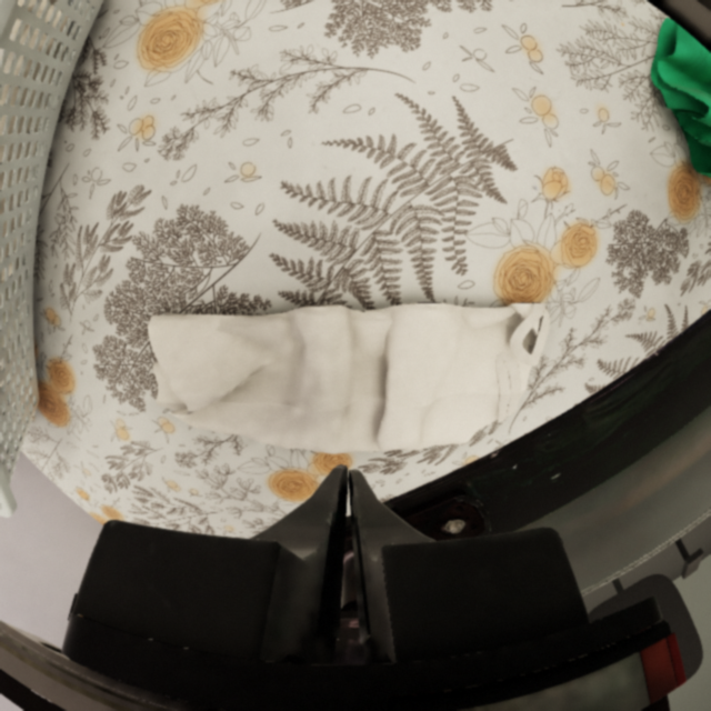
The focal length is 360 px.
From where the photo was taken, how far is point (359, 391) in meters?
0.18

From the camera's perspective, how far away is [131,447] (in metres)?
0.24

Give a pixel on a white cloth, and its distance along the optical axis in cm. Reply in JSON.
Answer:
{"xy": [288, 374], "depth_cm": 18.7}

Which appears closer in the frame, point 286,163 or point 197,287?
point 286,163

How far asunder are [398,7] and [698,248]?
0.26 meters

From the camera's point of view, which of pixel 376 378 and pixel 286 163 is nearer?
pixel 286 163

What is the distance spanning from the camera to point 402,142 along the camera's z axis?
152mm

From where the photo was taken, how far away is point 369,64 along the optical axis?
0.13m

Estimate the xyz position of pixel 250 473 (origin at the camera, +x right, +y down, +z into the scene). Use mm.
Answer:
(-79, 89, 253)

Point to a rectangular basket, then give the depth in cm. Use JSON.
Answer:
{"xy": [21, 380], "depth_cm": 17.3}

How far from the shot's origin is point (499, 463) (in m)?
0.25

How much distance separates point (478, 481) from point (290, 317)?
0.19 metres

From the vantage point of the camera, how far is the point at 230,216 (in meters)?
0.17

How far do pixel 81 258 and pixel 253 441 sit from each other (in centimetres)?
16.8

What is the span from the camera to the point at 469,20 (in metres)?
0.12

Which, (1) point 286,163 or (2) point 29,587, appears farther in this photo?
(2) point 29,587

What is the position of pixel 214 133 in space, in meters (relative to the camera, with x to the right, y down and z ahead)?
(-0.070, -0.110, 0.145)

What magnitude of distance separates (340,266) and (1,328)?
0.668 ft

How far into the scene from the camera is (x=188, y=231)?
0.17m
